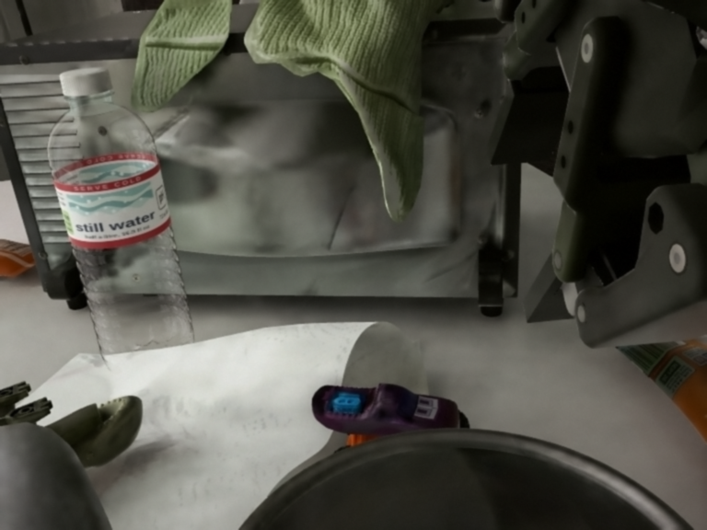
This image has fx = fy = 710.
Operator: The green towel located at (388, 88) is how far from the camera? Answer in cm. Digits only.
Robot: 37.4
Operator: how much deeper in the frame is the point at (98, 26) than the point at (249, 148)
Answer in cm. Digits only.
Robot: 9.8
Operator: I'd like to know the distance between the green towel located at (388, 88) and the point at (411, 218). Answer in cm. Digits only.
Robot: 10.4
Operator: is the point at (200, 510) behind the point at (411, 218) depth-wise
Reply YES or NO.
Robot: NO
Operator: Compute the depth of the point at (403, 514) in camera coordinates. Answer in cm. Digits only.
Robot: 28.0
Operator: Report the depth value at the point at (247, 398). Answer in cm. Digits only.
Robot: 39.6
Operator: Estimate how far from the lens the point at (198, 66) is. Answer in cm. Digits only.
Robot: 42.7
